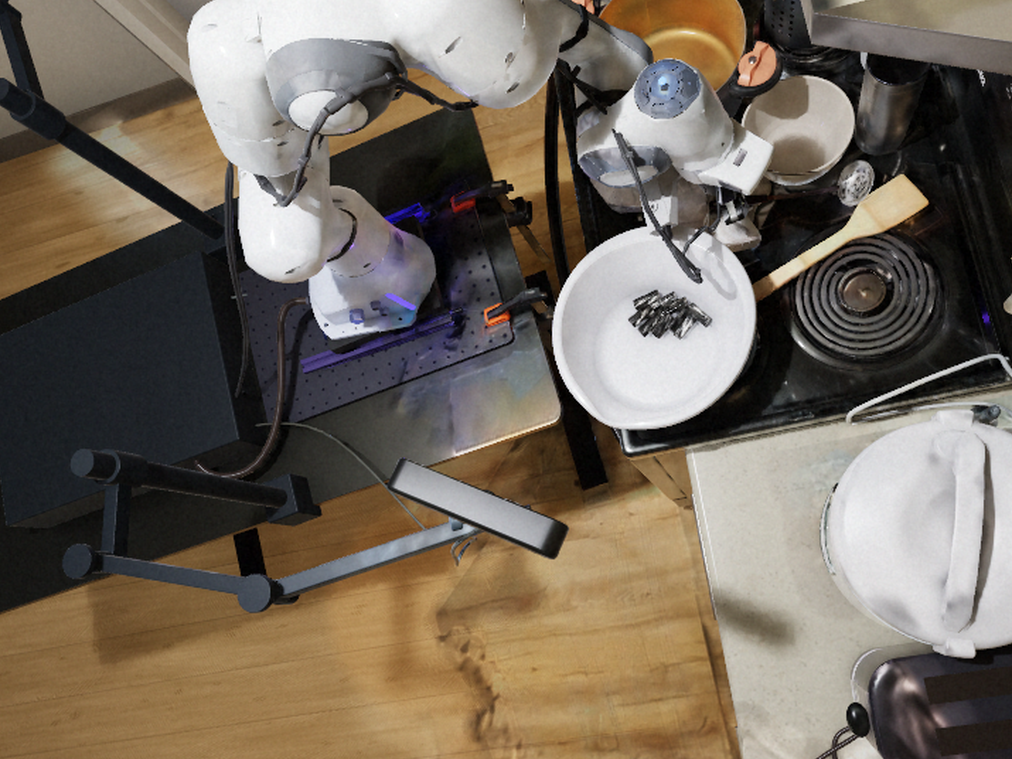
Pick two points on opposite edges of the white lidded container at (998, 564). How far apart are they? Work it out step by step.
True span ≈ 26.0 cm
Opposite edges: (900, 634), (1011, 433)
Apparent span = √((1011 − 900)² + (634 − 433)²) = 230 px
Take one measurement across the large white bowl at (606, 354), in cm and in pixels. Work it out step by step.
True span ≈ 27.6 cm
Opposite edges: (552, 327), (755, 327)
Apparent span = 755 − 552 = 203 px
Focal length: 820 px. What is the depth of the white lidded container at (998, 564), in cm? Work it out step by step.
Distance from the camera = focal length × true span / apparent span = 820 × 26.0 / 230 = 92.7 cm
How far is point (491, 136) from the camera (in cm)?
241.4
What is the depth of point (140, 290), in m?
1.449
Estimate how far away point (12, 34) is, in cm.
112.7
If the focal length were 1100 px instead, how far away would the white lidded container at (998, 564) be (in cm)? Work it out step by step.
Distance from the camera = focal length × true span / apparent span = 1100 × 26.0 / 230 = 124.3 cm
